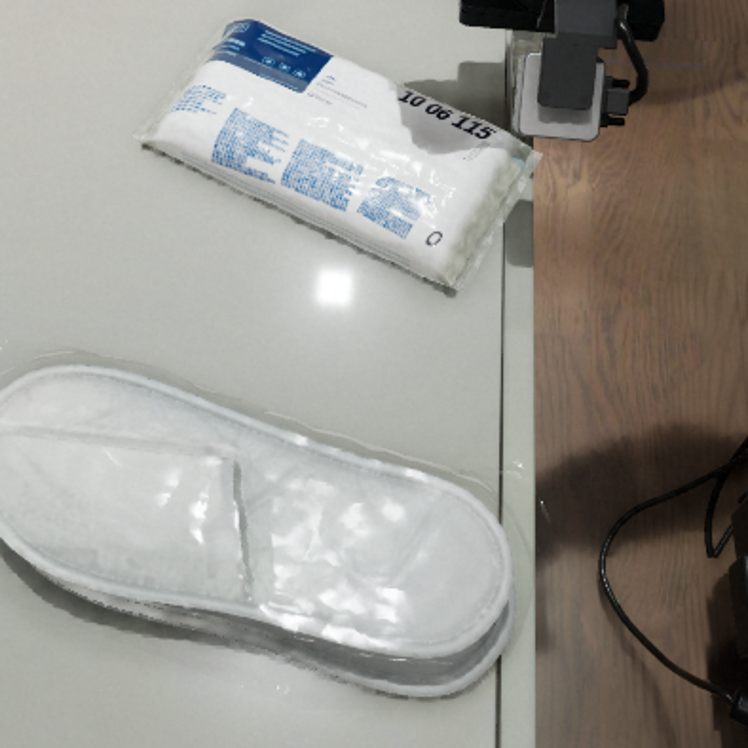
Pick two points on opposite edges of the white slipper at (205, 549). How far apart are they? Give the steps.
Actual size: about 13.1 cm
Endpoints: (176, 664), (244, 400)
Size in pixels = sqrt((244 - 176)^2 + (664 - 400)^2) = 273 px
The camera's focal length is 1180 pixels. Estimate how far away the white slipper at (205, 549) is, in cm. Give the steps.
Distance = focal length * actual size / size in pixels = 1180 * 13.1 / 273 = 56.6 cm
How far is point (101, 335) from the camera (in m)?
0.636
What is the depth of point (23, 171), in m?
0.680
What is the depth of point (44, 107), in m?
0.702
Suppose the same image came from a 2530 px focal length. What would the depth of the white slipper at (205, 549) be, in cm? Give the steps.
Distance = focal length * actual size / size in pixels = 2530 * 13.1 / 273 = 121.4 cm
